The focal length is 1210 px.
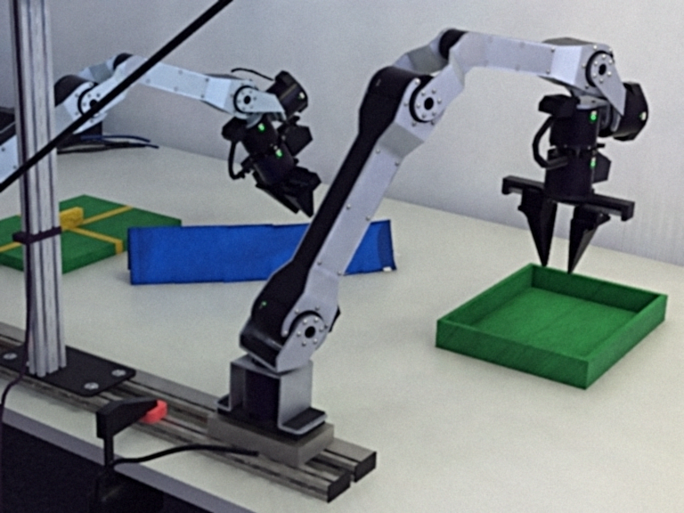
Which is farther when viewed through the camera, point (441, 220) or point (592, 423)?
point (441, 220)

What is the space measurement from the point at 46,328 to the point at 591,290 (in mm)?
786

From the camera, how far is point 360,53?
2188 millimetres

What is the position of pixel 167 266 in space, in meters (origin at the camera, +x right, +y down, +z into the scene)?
(-0.255, 0.015, 1.776)

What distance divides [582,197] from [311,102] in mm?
948

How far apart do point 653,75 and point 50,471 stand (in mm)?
1602

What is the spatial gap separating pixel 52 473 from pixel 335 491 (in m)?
1.634

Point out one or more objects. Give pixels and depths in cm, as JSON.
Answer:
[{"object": "box", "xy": [549, 310], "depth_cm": 172.1}]

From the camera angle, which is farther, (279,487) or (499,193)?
(499,193)

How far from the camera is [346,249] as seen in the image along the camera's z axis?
49.61 inches

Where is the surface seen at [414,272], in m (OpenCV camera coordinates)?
(0.112, 0.025, 1.860)

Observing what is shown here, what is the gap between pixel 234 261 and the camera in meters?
1.794

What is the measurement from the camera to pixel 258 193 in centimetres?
223.0

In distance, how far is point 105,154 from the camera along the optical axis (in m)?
2.452

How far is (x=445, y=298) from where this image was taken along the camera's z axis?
1.761m

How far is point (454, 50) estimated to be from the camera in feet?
4.154

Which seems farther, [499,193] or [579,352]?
[499,193]

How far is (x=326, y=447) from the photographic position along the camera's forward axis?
1284 mm
